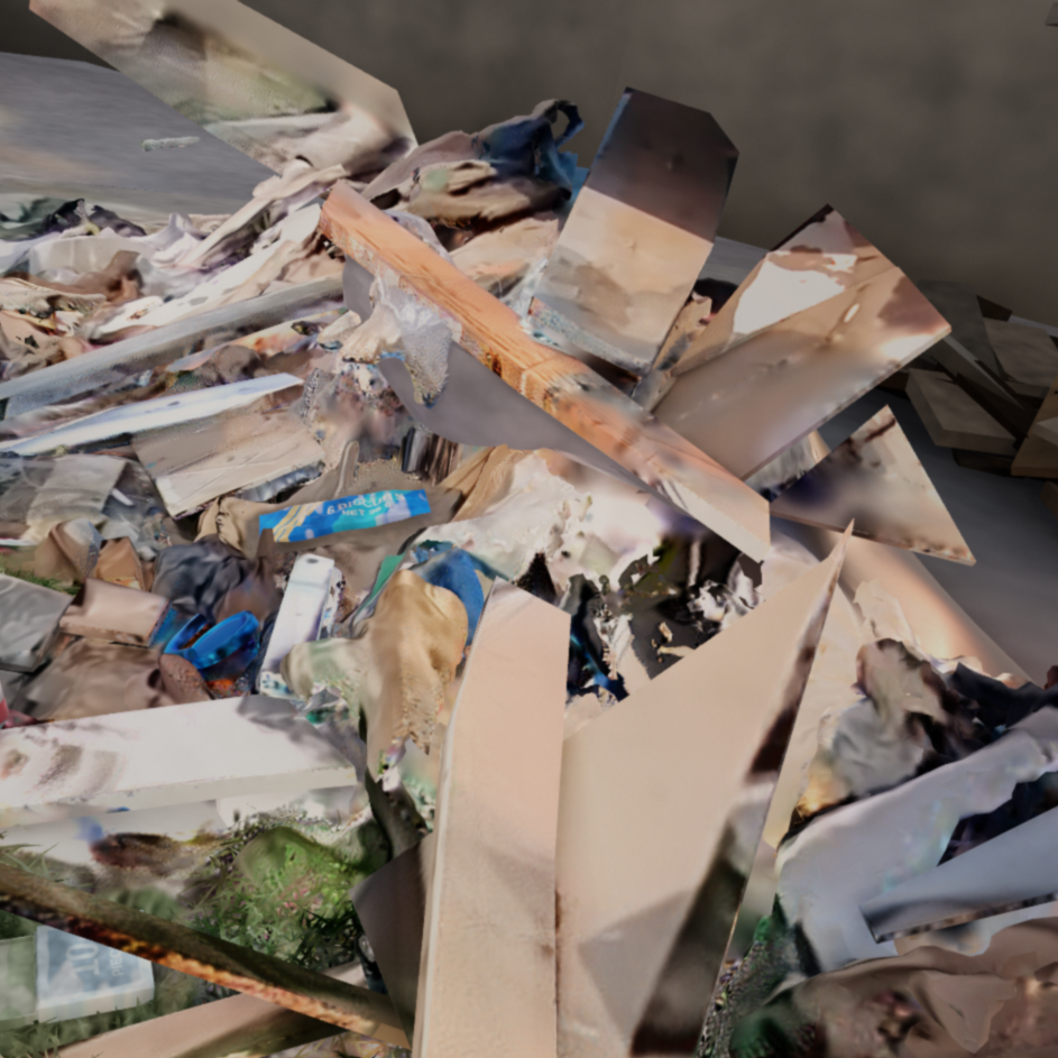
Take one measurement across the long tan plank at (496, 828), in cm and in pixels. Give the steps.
True size ≈ 7.0 cm
Opposite edges: (433, 826), (556, 830)
Apparent size = √((556 - 433)² + (830 - 826)²) = 123 px
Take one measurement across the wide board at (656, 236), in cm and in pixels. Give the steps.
True size ≈ 14.3 cm
Opposite edges: (575, 200), (707, 259)
Apparent size = √((707 - 575)² + (259 - 200)²) = 145 px
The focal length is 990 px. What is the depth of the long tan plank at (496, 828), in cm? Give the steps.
Distance from the camera = focal length × true size / apparent size = 990 × 7.0 / 123 = 56.3 cm
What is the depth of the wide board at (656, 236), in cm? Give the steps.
Distance from the camera = focal length × true size / apparent size = 990 × 14.3 / 145 = 97.6 cm
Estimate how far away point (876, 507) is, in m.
0.847
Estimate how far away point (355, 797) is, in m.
0.662
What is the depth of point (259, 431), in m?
1.035
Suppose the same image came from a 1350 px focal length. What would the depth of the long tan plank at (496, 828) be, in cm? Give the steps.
Distance from the camera = focal length × true size / apparent size = 1350 × 7.0 / 123 = 76.8 cm
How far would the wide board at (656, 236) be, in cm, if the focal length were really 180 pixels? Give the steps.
Distance from the camera = focal length × true size / apparent size = 180 × 14.3 / 145 = 17.8 cm
